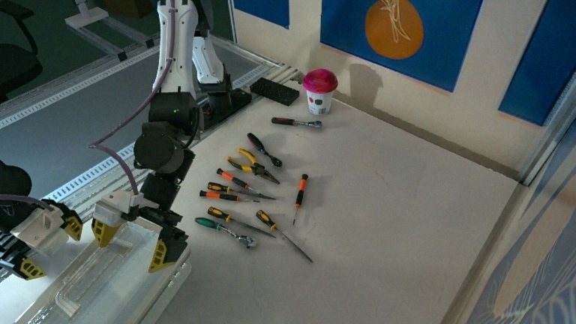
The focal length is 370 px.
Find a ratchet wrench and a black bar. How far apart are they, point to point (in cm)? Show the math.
Ratchet wrench: pixel (249, 243), depth: about 76.0 cm
Black bar: pixel (288, 97), depth: about 110.9 cm
Difference in the image plane: about 37.4 cm
Depth difference = 110.9 - 76.0 = 34.9 cm
Total distance = sqrt(difference in the image plane^2 + depth difference^2) = sqrt(37.4^2 + 34.9^2) = 51.2 cm
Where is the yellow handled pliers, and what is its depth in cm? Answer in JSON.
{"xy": [258, 167], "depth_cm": 92.1}
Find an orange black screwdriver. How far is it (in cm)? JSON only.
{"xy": [244, 186], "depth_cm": 88.2}
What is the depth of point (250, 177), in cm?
91.6
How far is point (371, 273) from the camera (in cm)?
72.9
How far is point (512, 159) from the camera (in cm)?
91.1
